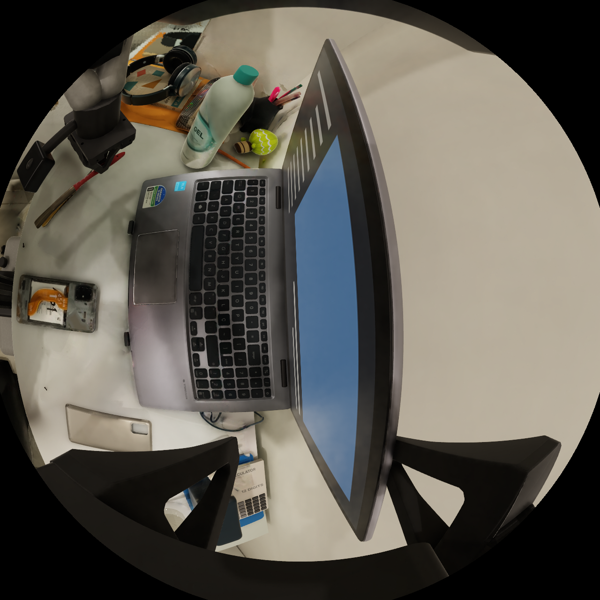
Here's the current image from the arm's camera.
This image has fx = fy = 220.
Input: Say whether I should move up or down, in my camera's view, to point at the grey laptop at column 251, row 268.
Output: up
Input: Say whether I should move up or down, in my camera's view, to point at the brush at column 89, row 176.
Output: up
Input: Say whether I should move up or down, in my camera's view, to point at the phone back cover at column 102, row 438.
Output: down
Input: Say whether I should move up or down, in my camera's view, to point at the open grey phone at column 56, row 295.
Output: up
